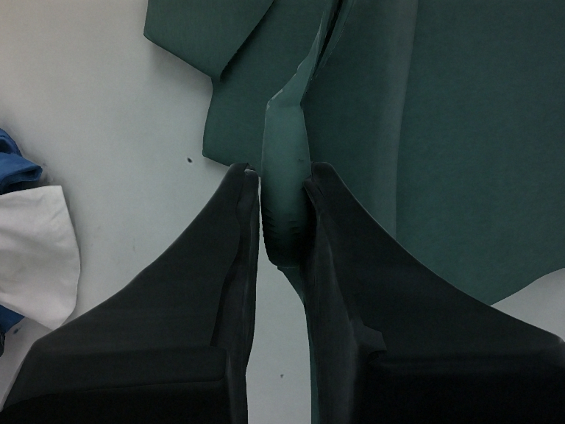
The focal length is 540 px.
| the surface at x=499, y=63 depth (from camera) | 22.9 cm. |
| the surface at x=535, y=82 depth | 24.4 cm. |
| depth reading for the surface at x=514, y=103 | 24.0 cm. |
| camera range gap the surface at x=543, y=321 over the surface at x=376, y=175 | 16.5 cm. |
